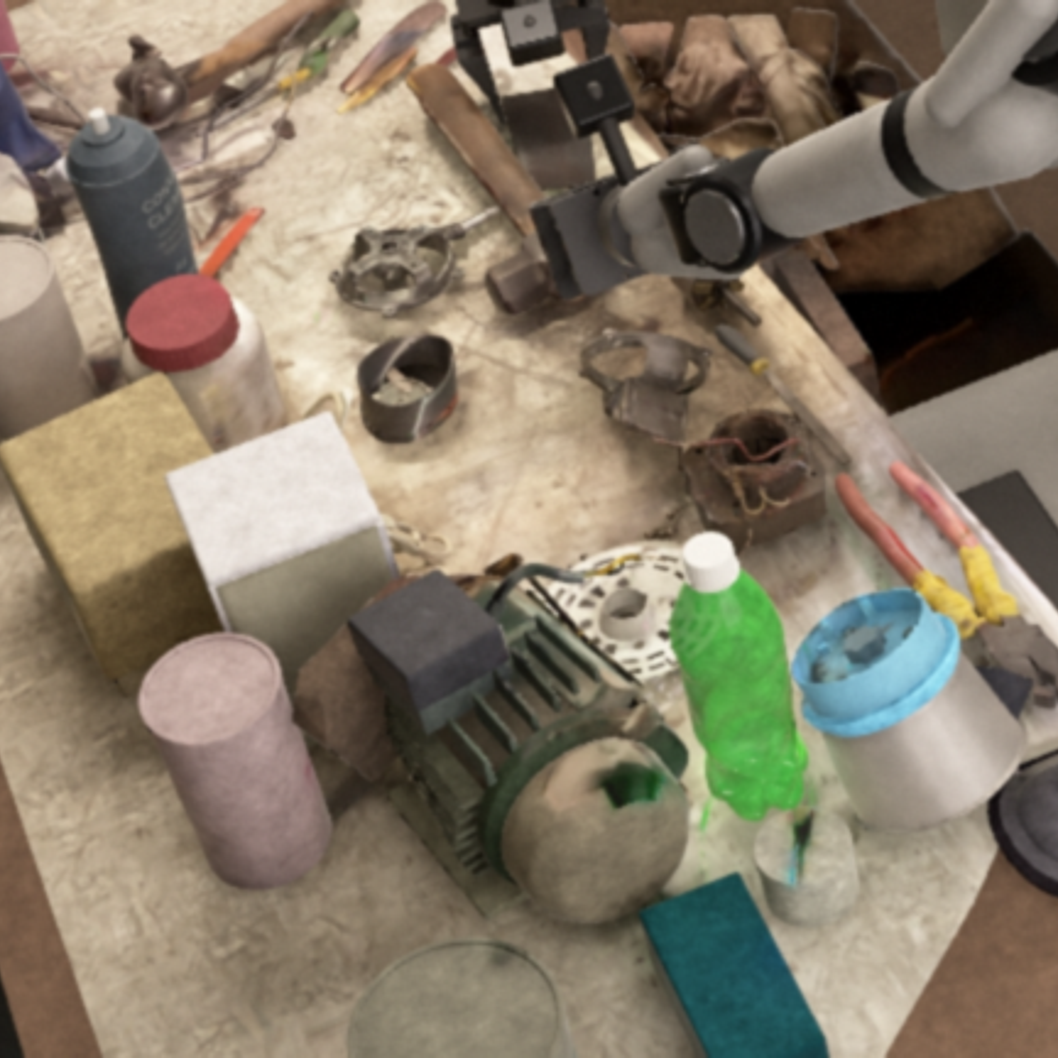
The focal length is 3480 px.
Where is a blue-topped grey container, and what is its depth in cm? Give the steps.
Pixel: (914, 731)
Edge pixels: (867, 593), (972, 807)
Size in the image = sqrt((972 - 867)**2 + (807 - 593)**2) = 238 px
True size ~ 14.7 cm
Distance = focal length * true size / size in the image = 3480 * 14.7 / 238 = 214.9 cm
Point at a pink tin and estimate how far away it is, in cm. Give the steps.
Pixel: (231, 809)
Edge pixels: (193, 639), (275, 886)
Size in the image = sqrt((275 - 193)**2 + (886 - 639)**2) = 260 px
True size ~ 17.0 cm
Distance = focal length * true size / size in the image = 3480 * 17.0 / 260 = 227.5 cm
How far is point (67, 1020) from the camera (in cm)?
217.6
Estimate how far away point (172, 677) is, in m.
2.154
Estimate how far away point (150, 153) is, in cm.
249.3
